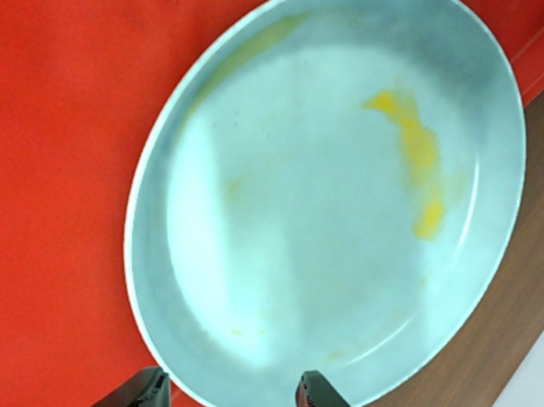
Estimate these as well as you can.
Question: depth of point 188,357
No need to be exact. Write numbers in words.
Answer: Nineteen centimetres

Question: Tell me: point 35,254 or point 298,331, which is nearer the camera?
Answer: Point 35,254

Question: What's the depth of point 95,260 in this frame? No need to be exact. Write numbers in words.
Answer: Seventeen centimetres

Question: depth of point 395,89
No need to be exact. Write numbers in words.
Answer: Twenty centimetres

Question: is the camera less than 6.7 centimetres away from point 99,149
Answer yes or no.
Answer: No

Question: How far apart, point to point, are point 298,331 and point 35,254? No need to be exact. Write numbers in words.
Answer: Twelve centimetres

